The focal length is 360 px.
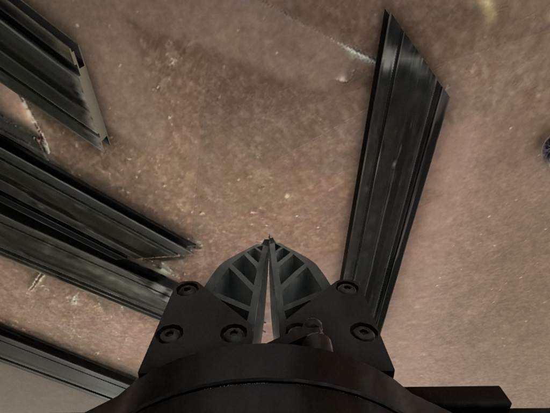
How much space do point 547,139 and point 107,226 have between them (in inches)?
12.07

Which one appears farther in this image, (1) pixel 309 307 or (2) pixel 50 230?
(2) pixel 50 230

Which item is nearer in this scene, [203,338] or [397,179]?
[203,338]

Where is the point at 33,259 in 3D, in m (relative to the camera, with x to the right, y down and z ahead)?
(-0.191, 0.042, 0.285)

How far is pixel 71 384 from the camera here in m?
0.389

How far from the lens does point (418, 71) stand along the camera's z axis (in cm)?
20.3

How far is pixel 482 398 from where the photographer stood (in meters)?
0.072

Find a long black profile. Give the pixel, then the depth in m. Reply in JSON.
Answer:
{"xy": [135, 236], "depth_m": 0.272}

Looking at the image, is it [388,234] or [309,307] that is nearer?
[309,307]

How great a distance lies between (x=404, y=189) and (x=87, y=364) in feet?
1.189

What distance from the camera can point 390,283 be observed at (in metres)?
0.301

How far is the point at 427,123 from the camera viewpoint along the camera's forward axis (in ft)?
0.734

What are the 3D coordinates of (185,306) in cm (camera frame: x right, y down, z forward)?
(-2.3, 2.5, 9.2)

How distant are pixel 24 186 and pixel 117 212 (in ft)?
0.204

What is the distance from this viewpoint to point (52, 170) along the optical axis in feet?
0.825

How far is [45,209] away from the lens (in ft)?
0.844

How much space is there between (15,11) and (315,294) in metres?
0.208

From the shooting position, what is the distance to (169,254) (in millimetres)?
282
